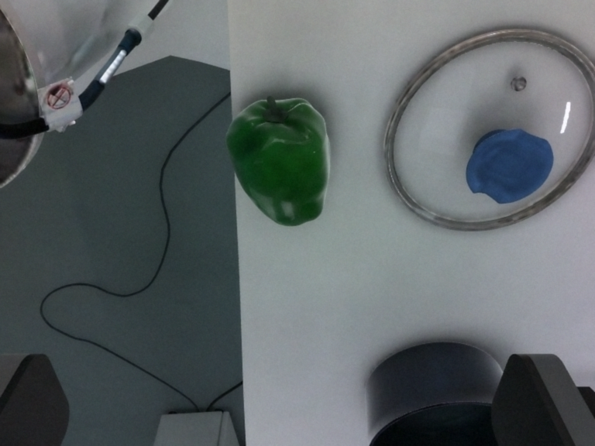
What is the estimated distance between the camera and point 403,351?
52.2 centimetres

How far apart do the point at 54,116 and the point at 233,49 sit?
0.516ft

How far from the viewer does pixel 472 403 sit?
0.448 m

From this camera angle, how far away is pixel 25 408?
8.1 centimetres

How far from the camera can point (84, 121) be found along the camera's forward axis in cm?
117.7

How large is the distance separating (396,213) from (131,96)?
2.982ft

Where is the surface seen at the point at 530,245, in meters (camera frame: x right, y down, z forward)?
(0.217, 0.021, 0.448)

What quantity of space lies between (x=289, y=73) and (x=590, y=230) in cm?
30.9

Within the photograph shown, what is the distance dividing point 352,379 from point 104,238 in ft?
3.397

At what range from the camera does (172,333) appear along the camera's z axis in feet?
5.241

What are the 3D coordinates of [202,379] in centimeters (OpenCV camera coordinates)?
(-34.3, 56.7, 173.3)

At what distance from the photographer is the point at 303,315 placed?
1.644 feet

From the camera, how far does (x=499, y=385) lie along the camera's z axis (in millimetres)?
93

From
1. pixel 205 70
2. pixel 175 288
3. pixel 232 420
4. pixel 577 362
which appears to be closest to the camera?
pixel 577 362

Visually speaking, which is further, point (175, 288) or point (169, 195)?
point (175, 288)

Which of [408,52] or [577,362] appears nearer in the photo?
[408,52]

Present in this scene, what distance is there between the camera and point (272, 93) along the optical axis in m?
0.367
